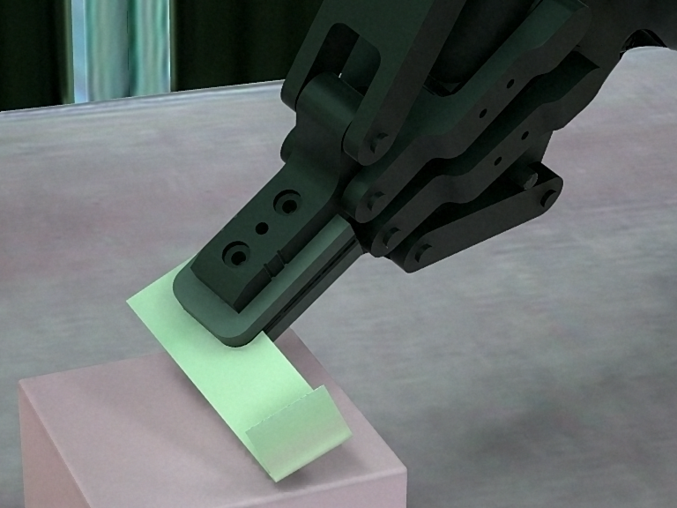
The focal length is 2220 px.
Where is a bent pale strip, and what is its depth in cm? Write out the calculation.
Position in the image: (273, 421)
Opposite edges: (205, 396), (272, 341)
Span in the image = √((272 − 205)² + (396 − 341)²) = 87 px
Actual span ≈ 1.9 cm
Depth = focal length × actual span ÷ span in the image = 2220 × 1.9 ÷ 87 = 48.5 cm
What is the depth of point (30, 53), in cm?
118.3
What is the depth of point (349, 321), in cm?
68.0
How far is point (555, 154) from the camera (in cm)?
79.1
